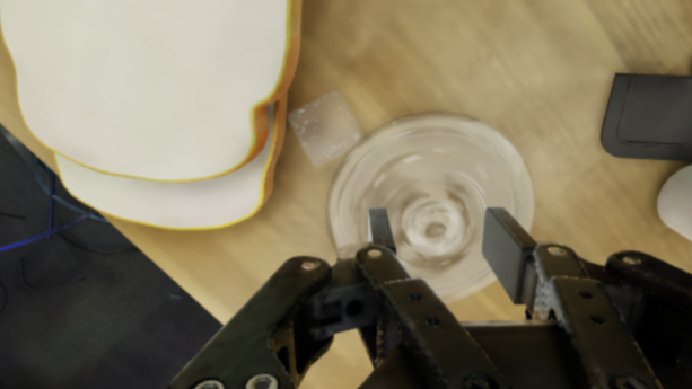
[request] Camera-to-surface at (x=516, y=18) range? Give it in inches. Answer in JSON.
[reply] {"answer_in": 6.8}
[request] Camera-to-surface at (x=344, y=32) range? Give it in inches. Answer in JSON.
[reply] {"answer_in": 7.0}
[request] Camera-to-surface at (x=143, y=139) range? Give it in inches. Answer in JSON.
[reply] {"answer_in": 6.1}
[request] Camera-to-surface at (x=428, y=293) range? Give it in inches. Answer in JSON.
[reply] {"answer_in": 3.8}
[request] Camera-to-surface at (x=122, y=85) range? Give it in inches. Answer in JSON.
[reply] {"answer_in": 5.9}
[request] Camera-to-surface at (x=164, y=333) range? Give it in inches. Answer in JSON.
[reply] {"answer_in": 43.4}
